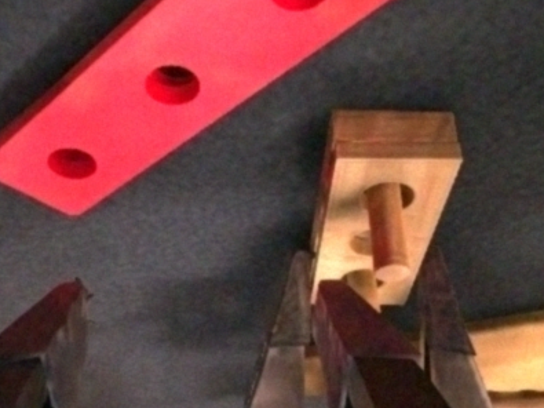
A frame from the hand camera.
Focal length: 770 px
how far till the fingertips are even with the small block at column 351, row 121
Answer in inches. Looks like 1.7 in.
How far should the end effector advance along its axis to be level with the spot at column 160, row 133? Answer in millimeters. Still 36 mm.
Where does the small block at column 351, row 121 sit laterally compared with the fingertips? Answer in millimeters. Probably 34 mm to the right.
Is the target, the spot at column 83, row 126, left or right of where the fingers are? Left, that's it.
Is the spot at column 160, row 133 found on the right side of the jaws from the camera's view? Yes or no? No.
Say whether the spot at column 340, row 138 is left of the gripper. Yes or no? No.
